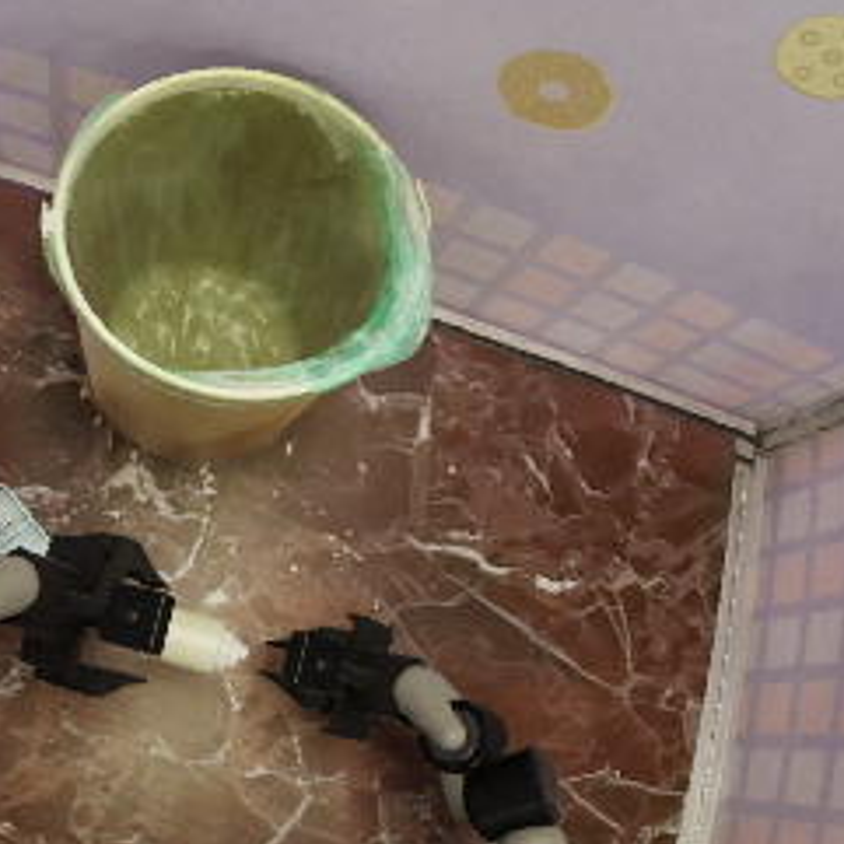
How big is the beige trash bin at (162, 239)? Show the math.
True size: about 26.2 cm
Edge pixels: (177, 73), (302, 409)
Size in the image = sqrt((302 - 177)^2 + (409 - 73)^2) = 358 px
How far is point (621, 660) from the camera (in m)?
0.872
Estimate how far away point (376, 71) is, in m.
0.642
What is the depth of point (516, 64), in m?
0.600
